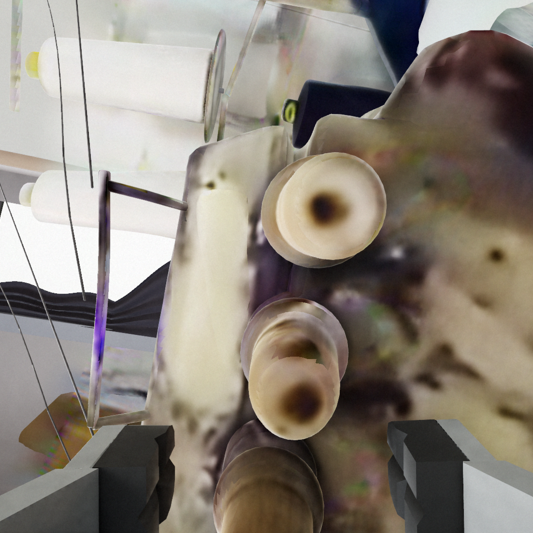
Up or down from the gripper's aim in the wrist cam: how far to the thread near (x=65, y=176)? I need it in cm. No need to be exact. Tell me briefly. Moving 7 cm up aligns it.
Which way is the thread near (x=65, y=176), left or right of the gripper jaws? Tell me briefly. The thread near (x=65, y=176)? left.
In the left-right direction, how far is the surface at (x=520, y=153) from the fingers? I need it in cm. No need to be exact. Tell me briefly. Something like 6 cm right.
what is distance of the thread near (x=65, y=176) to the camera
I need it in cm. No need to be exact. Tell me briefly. It's 14 cm away.
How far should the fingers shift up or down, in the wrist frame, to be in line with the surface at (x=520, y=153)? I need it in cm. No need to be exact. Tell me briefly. Offset is 7 cm up.
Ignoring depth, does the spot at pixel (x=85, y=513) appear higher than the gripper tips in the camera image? No.
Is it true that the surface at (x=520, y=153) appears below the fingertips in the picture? No.
